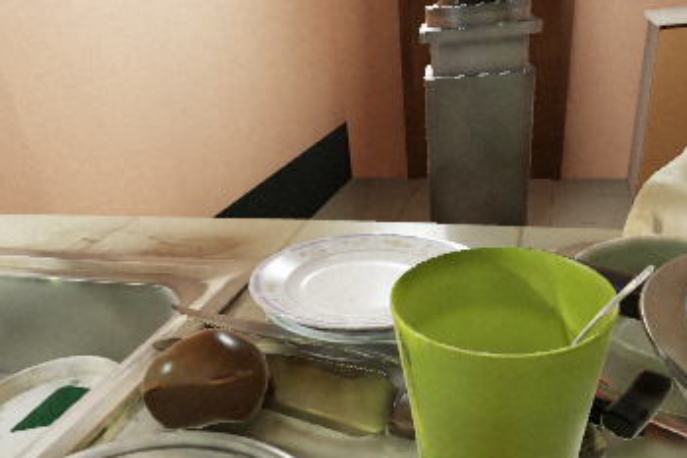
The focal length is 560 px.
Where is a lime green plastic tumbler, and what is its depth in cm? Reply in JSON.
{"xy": [481, 311], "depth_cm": 28.4}
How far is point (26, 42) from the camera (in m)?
1.405
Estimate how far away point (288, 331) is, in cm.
42.5
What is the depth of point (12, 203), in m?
1.401
